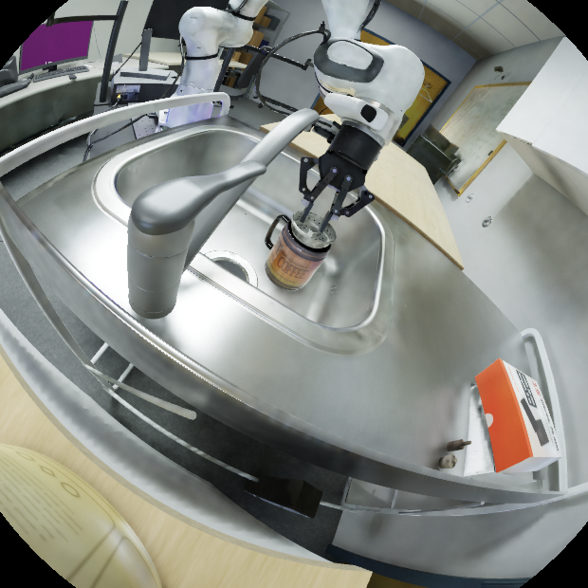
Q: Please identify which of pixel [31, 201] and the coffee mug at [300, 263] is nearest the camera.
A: Pixel [31, 201]
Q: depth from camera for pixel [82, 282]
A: 0.117 m
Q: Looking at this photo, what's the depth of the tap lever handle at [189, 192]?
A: 0.136 m
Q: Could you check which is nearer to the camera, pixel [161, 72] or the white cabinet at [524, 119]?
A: The white cabinet at [524, 119]
